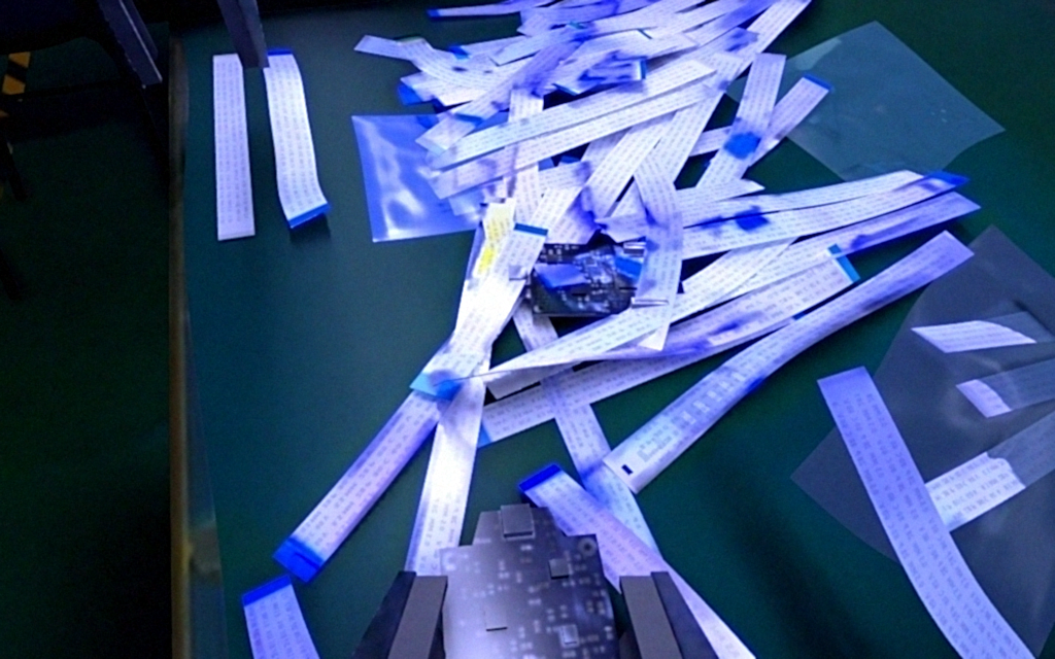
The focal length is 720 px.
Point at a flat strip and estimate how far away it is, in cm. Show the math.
Pixel: (447, 456)
Edges: (427, 471), (469, 481)
Size in the image = √((469 − 427)² + (481 − 471)²) = 43 px
Physical size ≈ 1.4 cm
Depth = focal length × physical size ÷ size in the image = 720 × 1.4 ÷ 43 = 23.4 cm
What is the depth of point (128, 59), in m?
0.30
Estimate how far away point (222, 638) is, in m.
0.21
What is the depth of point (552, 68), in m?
0.40
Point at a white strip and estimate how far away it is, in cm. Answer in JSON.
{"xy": [355, 482], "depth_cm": 23.7}
